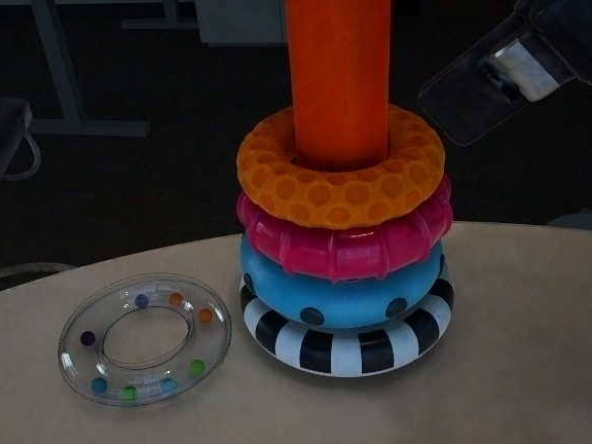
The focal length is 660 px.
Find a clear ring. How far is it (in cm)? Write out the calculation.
Location: (211, 312)
Edge pixels: (60, 370), (229, 314)
Size in pixels = √((229 - 60)² + (370 - 314)²) = 178 px
Actual size ≈ 8.1 cm
Depth = focal length · actual size / size in pixels = 660 · 8.1 / 178 = 30.0 cm
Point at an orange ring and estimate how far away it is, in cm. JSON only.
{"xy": [329, 201], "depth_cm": 25.0}
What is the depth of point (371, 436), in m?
0.28
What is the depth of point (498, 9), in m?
0.26
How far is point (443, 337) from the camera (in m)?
0.32
